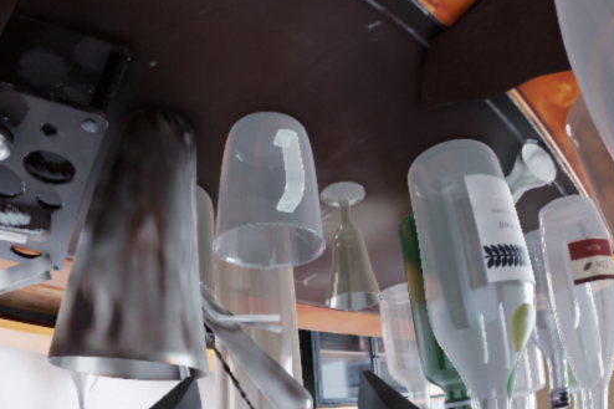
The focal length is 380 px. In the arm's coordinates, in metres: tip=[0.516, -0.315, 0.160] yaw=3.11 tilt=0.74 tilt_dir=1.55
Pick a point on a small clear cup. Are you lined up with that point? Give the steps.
Small clear cup: pixel (267, 210)
Spot straight below the gripper: (262, 30)
Error right in the picture ≈ -0.002 m
Error up in the picture ≈ -0.063 m
Picture right, in the arm's axes = (cos(yaw), sin(yaw)) = (cos(3.11), sin(3.11)) = (-1.000, 0.032)
Picture up, in the arm's axes = (-sin(yaw), cos(yaw)) = (-0.032, -1.000)
Move = error right × picture right + error up × picture up = -0.002 × (-1.000, 0.032) + (-0.063) × (-0.032, -1.000) = (0.004, 0.063) m
Goal = tip + move = (0.516, -0.315) + (0.004, 0.063) = (0.520, -0.252) m
Distance to move = √(0.004² + 0.063²) = 0.063 m
Lined up (within 0.02 m)? 0.063 ≥ 0.02, so no
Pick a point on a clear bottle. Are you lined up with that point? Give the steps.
Clear bottle: pixel (578, 276)
Spot straight below the gripper: (262, 30)
Error right in the picture ≈ 0.309 m
Error up in the picture ≈ -0.175 m
Picture right, in the arm's axes = (cos(yaw), sin(yaw)) = (cos(3.11), sin(3.11)) = (-1.000, 0.032)
Picture up, in the arm's axes = (-sin(yaw), cos(yaw)) = (-0.032, -1.000)
Move = error right × picture right + error up × picture up = 0.309 × (-1.000, 0.032) + (-0.175) × (-0.032, -1.000) = (-0.303, 0.185) m
Goal = tip + move = (0.516, -0.315) + (-0.303, 0.185) = (0.213, -0.130) m
Distance to move = √((-0.303)² + 0.185²) = 0.355 m
Lined up (within 0.02 m)? 0.355 ≥ 0.02, so no
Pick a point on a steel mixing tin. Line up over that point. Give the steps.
Steel mixing tin: pixel (119, 262)
Spot straight below the gripper: (262, 30)
Error right in the picture ≈ -0.077 m
Error up in the picture ≈ -0.044 m
Picture right, in the arm's axes = (cos(yaw), sin(yaw)) = (cos(3.11), sin(3.11)) = (-1.000, 0.032)
Picture up, in the arm's axes = (-sin(yaw), cos(yaw)) = (-0.032, -1.000)
Move = error right × picture right + error up × picture up = -0.077 × (-1.000, 0.032) + (-0.044) × (-0.032, -1.000) = (0.078, 0.042) m
Goal = tip + move = (0.516, -0.315) + (0.078, 0.042) = (0.594, -0.273) m
Distance to move = √(0.078² + 0.042²) = 0.089 m
Lined up already (within 0.02 m)? 0.089 ≥ 0.02, so no
